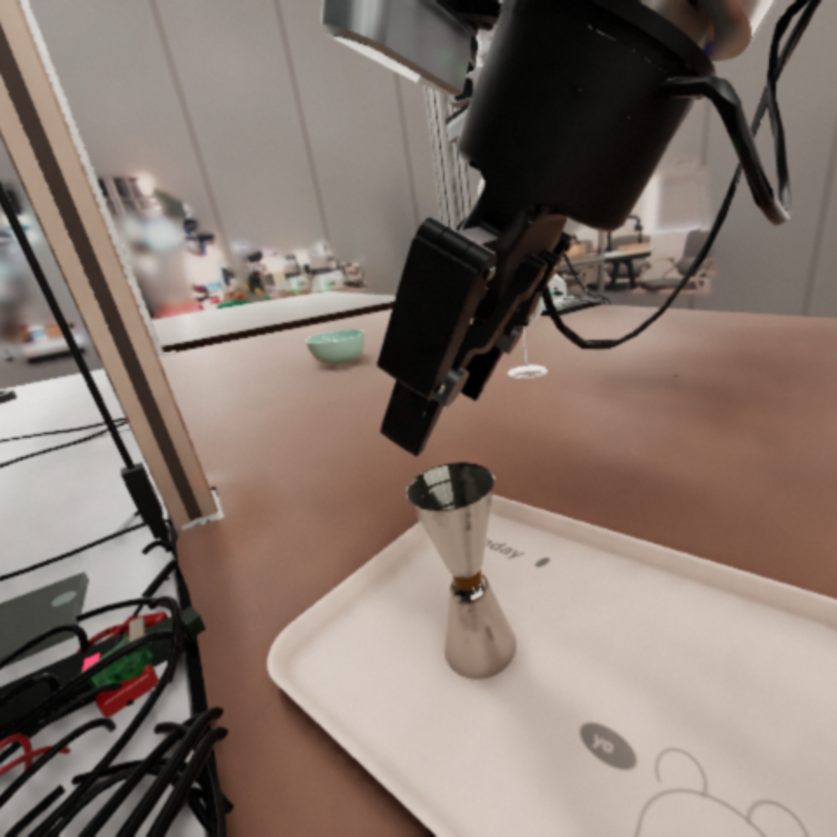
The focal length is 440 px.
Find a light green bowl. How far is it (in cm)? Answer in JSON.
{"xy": [323, 349], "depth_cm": 96.7}
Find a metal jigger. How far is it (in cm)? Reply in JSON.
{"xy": [457, 485], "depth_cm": 25.0}
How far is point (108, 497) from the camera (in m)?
0.535
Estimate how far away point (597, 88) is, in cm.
13.0
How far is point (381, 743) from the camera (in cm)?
22.5
